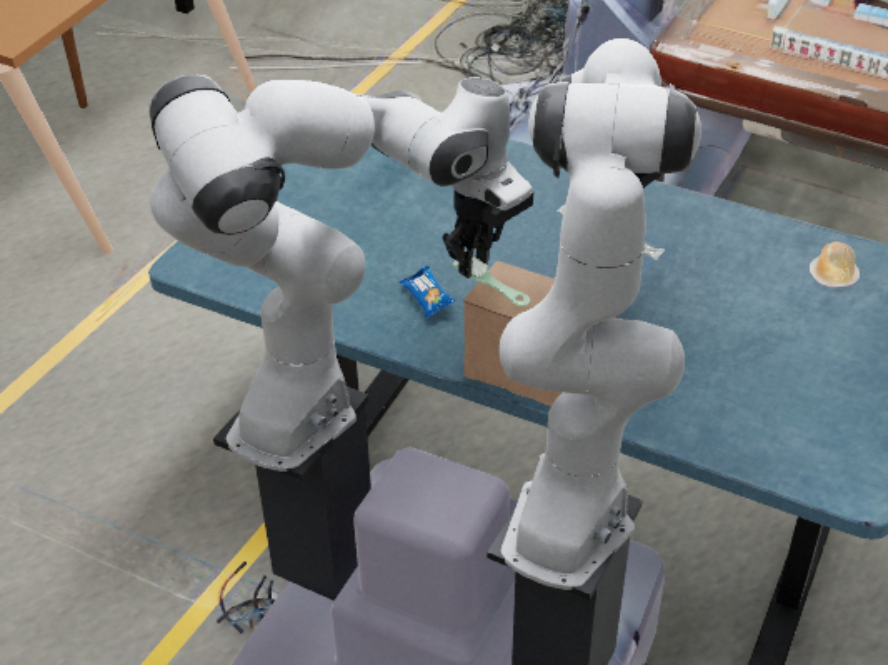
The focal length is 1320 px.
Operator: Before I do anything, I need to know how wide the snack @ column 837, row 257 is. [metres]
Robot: 0.09m
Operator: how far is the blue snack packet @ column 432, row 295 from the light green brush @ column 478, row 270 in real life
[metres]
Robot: 0.24m
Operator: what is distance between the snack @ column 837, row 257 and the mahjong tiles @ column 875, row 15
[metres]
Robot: 1.03m
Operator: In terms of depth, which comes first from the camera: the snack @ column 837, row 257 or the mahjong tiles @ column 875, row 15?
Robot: the snack
